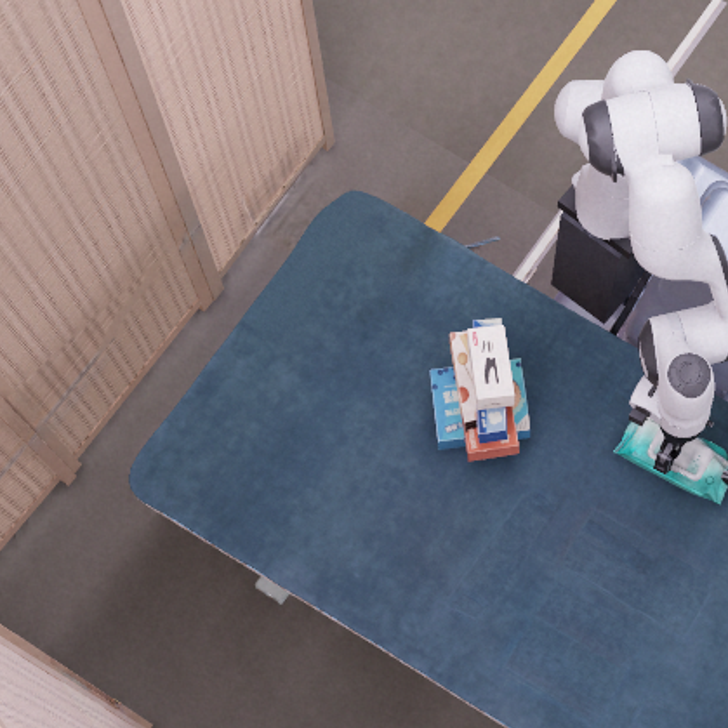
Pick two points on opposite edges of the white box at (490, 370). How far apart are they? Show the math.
True size ~ 13.8 cm
Edge pixels: (484, 326), (496, 408)
Size in the image = sqrt((496 - 484)**2 + (408 - 326)**2) = 83 px
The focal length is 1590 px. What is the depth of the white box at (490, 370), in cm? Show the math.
Depth = focal length * true size / size in the image = 1590 * 13.8 / 83 = 264.4 cm
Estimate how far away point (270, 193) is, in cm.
366.3
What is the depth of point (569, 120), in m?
2.643
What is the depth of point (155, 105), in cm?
290.2
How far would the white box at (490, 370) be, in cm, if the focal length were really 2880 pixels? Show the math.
Depth = focal length * true size / size in the image = 2880 * 13.8 / 83 = 478.8 cm
